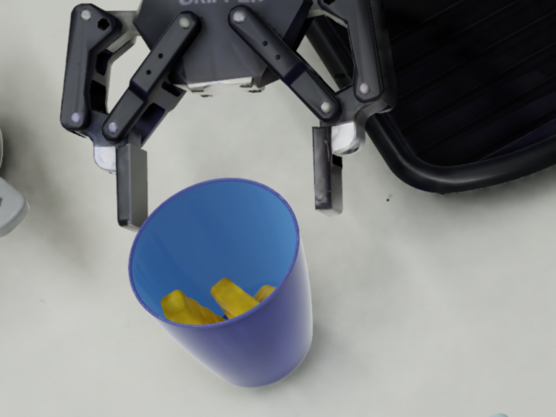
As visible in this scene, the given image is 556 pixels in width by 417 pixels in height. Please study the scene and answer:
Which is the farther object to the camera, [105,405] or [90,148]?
[90,148]

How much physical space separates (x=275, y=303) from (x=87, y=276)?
158mm

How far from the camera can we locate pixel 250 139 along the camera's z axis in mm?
1034

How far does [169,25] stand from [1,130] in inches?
7.30

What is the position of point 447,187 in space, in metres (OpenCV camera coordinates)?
(0.078, -0.010, 0.951)

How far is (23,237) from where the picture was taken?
1.038 meters

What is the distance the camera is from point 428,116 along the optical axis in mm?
1009

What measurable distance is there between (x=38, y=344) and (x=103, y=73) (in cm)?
14.0

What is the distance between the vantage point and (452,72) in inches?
40.15

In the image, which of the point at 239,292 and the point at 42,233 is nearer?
the point at 239,292

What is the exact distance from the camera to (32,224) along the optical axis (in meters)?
1.041

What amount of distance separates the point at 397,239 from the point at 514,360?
0.090m

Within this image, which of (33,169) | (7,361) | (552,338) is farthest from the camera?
(33,169)

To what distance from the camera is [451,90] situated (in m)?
1.015

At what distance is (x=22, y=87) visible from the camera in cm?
109.6

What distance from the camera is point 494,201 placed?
974mm

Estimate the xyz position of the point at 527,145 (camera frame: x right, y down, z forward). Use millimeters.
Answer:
(115, -29, 956)

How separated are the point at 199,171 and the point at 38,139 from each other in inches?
3.78

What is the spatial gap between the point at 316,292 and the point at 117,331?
3.88 inches

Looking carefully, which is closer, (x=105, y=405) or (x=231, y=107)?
(x=105, y=405)

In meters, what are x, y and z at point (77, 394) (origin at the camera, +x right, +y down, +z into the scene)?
(-0.095, 0.088, 0.975)

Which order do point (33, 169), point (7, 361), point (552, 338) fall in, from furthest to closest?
point (33, 169) > point (7, 361) > point (552, 338)

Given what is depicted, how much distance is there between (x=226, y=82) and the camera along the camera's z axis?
36.11 inches
